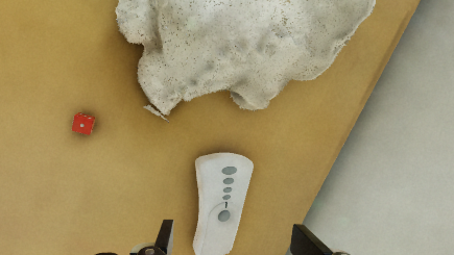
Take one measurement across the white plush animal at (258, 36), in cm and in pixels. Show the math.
Actual span ≈ 16.8 cm
Endpoints: (124, 36), (352, 36)
Span in pixels = 352 - 124 = 228 px
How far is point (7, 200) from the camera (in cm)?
20.4
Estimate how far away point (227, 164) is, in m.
0.223
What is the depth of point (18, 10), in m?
0.161
